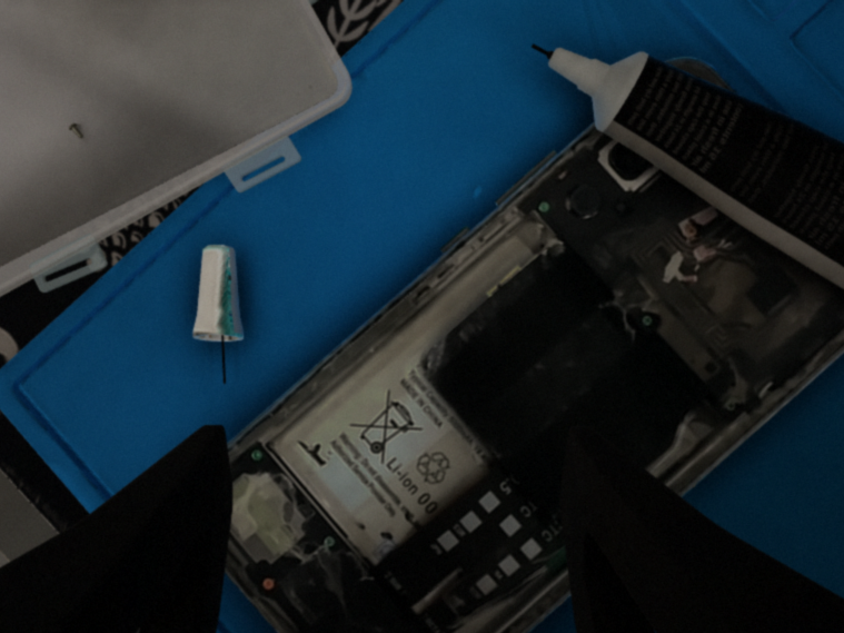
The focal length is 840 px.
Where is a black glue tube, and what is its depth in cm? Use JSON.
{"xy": [823, 201], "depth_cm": 17.7}
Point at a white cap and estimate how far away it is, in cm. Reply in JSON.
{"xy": [219, 326], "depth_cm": 19.2}
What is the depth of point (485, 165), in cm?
20.4
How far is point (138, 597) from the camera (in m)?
0.081
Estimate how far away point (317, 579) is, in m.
0.193
